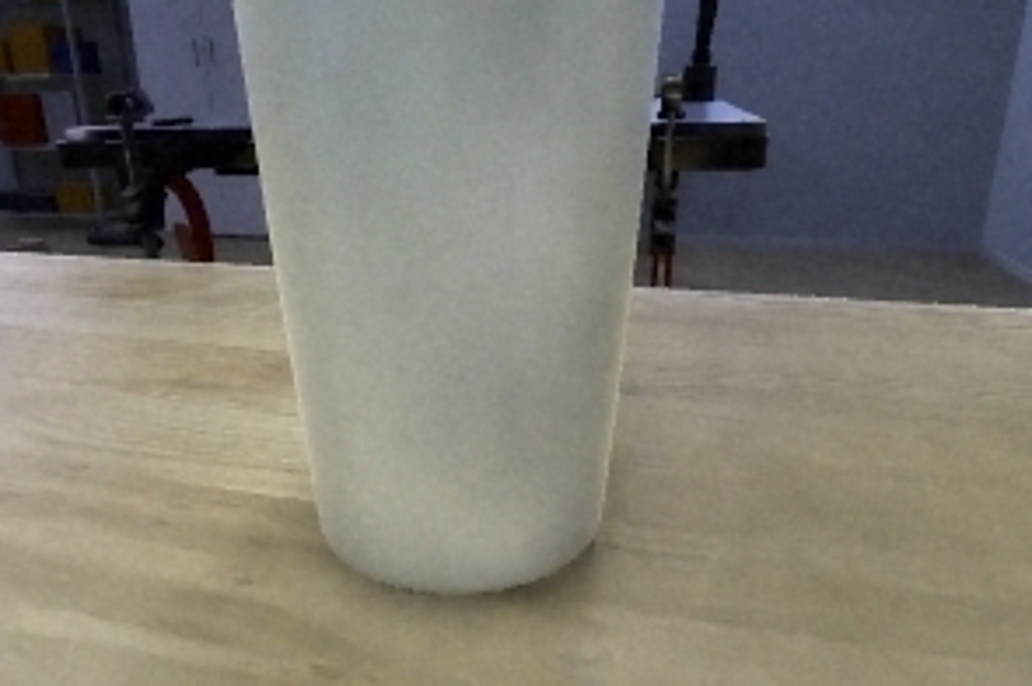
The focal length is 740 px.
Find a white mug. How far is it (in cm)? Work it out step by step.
Location: (495, 327)
Opposite edges: (269, 236), (636, 236)
Apparent span = 636 - 269 = 367 px
Actual span ≈ 7.0 cm
Distance = focal length · actual span / apparent span = 740 · 7.0 / 367 = 14.1 cm
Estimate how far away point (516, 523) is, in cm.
14.6
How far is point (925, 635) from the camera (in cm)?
14.0
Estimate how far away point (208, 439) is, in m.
0.224
